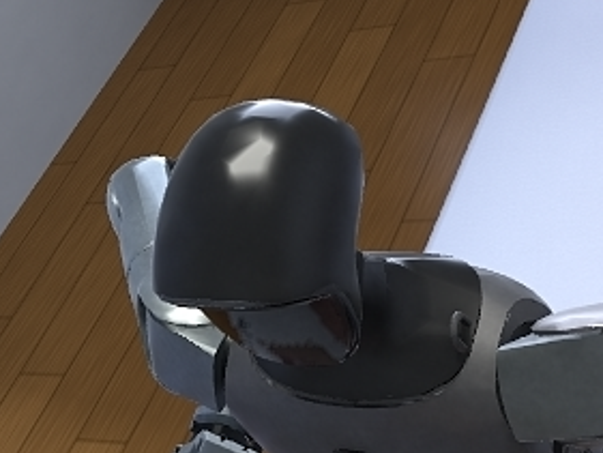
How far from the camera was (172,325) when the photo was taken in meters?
0.968

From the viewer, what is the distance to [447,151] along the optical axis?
2.890 meters

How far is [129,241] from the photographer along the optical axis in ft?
3.478

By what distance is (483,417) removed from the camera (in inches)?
33.84

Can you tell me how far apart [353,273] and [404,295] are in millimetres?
107

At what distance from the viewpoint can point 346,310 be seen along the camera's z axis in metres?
0.785

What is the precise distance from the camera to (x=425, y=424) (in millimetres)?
872

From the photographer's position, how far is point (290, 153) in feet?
2.483

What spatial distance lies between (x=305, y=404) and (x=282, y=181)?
0.209 meters

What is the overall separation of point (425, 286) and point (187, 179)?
0.631 feet

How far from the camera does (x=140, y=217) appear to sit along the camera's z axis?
1.072 meters

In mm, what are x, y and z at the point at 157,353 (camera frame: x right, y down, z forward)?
(-101, 89, 990)

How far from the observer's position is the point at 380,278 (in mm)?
869

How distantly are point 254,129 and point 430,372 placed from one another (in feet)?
0.658

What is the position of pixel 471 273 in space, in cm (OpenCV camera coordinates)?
(10.3, 2.9, 89.5)

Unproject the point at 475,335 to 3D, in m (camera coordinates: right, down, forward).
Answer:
(0.103, 0.066, 0.869)
